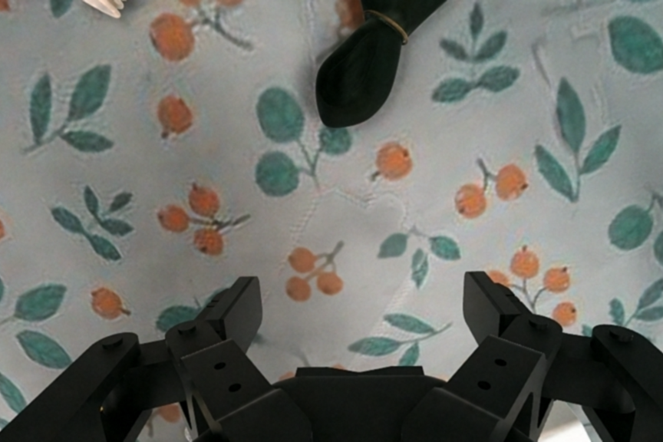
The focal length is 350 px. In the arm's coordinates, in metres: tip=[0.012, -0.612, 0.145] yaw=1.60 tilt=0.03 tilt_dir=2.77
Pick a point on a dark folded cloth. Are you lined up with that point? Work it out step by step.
Dark folded cloth: pixel (338, 82)
Going straight down, the gripper lands at: (359, 231)
Gap right in the picture ≈ -0.009 m
Gap up in the picture ≈ 0.095 m
Picture right, in the arm's axes = (cos(yaw), sin(yaw)) = (cos(1.60), sin(1.60)) = (-0.029, 1.000)
Picture up, in the arm's axes = (-sin(yaw), cos(yaw)) = (-1.000, -0.029)
Move = gap right · picture right + gap up · picture up = -0.009 · (-0.029, 1.000) + 0.095 · (-1.000, -0.029) = (-0.095, -0.012) m
Goal = tip + move = (0.012, -0.612) + (-0.095, -0.012) = (-0.083, -0.624) m
Length of the move = √((-0.095)² + (-0.012)²) = 0.096 m
Lined up (within 0.02 m)? 0.096 ≥ 0.02, so no
